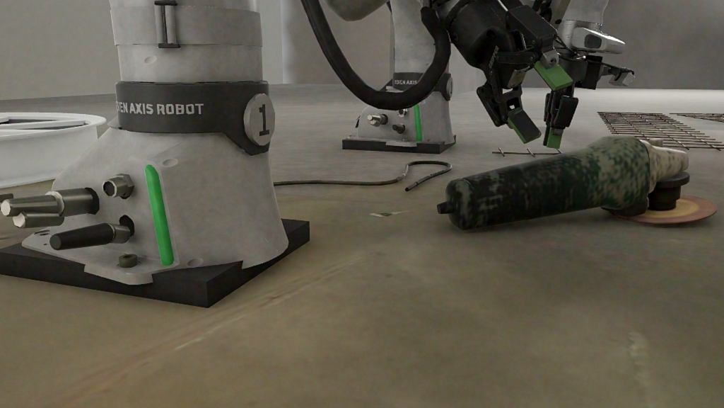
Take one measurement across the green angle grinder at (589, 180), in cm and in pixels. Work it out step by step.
Real size ≈ 27.1 cm
Edge pixels: (446, 185), (690, 177)
Size in pixels = sqrt((690 - 446)^2 + (185 - 177)^2) = 244 px
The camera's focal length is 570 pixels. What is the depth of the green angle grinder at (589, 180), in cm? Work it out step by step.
Depth = focal length * real size / size in pixels = 570 * 27.1 / 244 = 63.3 cm
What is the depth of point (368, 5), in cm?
69.2
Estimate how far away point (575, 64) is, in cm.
102.0
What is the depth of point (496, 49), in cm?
67.3
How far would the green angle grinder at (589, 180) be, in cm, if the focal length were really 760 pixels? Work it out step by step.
Depth = focal length * real size / size in pixels = 760 * 27.1 / 244 = 84.4 cm
